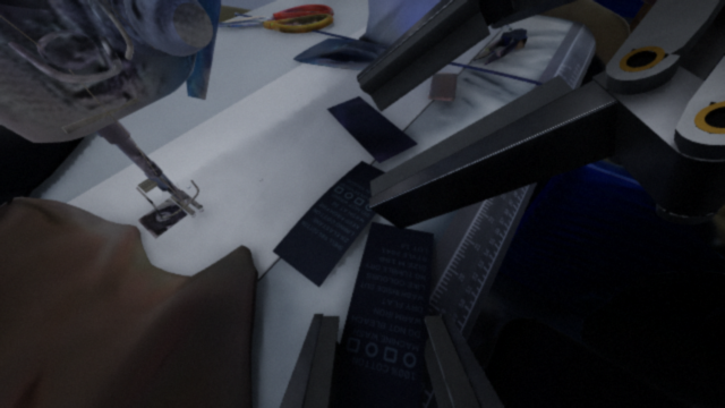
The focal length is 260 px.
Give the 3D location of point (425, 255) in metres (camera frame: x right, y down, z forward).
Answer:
(0.037, 0.030, 0.150)

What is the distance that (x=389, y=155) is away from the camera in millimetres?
208

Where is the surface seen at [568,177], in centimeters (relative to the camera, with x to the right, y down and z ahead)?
(43.3, -5.6, 53.7)

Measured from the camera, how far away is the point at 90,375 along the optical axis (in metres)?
0.12

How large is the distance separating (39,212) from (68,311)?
67 millimetres

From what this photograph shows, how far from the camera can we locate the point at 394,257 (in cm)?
14.9

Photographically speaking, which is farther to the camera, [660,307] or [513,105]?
[660,307]

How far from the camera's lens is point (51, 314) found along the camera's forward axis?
13.0cm

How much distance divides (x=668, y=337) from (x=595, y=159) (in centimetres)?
78.9

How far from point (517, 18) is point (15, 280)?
0.27m

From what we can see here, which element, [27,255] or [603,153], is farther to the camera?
[27,255]

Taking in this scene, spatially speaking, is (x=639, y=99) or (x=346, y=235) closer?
(x=639, y=99)

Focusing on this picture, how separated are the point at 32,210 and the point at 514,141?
0.821 feet

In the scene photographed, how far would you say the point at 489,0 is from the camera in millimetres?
111

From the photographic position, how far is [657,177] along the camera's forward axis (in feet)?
0.17

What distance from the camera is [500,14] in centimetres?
11.6

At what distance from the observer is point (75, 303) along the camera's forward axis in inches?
5.47

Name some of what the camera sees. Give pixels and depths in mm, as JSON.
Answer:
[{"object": "dark thread snips", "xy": [518, 39], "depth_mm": 306}, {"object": "small brown slab", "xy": [442, 85], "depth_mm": 264}]
